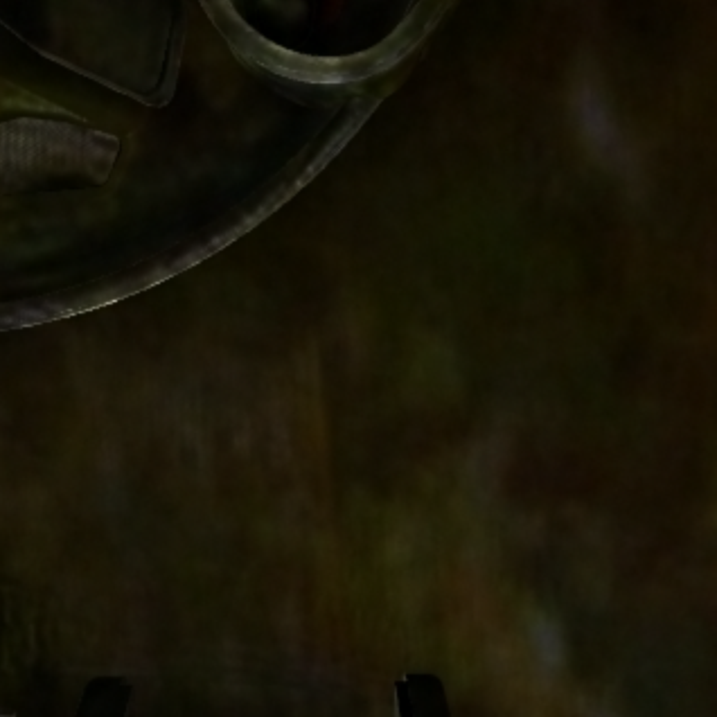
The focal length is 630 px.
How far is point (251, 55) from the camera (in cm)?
13.4
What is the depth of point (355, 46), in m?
0.160
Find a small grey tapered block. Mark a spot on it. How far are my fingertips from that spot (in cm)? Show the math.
Where the fingertips would meet: pixel (266, 697), depth ≈ 11.0 cm
Small grey tapered block: pixel (75, 149), depth ≈ 17.7 cm
Forward = object depth − fingertip depth = 17.7 − 11.0 = 6.7 cm
Right of the fingertips ≈ -5.7 cm
Down from the fingertips ≈ -11.4 cm
Distance = √(forward² + right² + down²) = √(6.7² + (-5.7)² + (-11.4)²) = 14.4 cm
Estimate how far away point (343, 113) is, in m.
0.146
